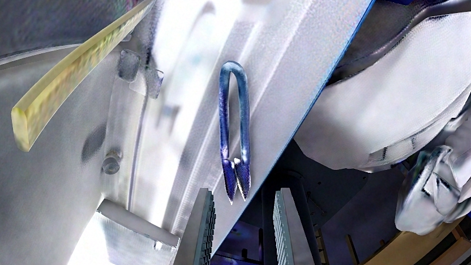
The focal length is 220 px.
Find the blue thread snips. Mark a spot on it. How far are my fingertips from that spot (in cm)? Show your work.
Where the fingertips would meet: at (244, 205), depth ~ 12.8 cm
Blue thread snips: at (244, 130), depth ~ 16.2 cm
Forward = object depth - fingertip depth = 16.2 - 12.8 = 3.4 cm
Right of the fingertips ~ -0.1 cm
Down from the fingertips ~ -4.9 cm
Straight-line distance = sqrt(forward**2 + right**2 + down**2) = sqrt(3.4**2 + (-0.1)**2 + (-4.9)**2) = 6.0 cm
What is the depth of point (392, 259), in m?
0.818
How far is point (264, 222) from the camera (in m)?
0.658
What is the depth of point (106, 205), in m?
0.213
